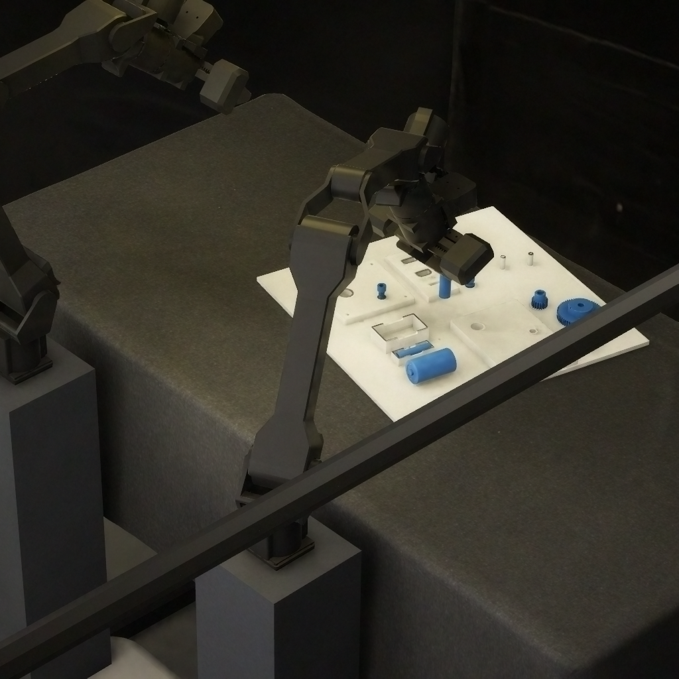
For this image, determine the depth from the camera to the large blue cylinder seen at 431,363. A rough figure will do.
3.1 m
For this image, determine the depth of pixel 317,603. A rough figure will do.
2.9 m
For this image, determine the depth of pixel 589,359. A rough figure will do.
3.2 m
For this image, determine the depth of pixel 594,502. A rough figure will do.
3.0 m
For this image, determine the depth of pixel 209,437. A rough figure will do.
3.1 m
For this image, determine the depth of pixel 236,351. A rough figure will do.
3.2 m
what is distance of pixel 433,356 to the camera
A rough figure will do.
3.1 m
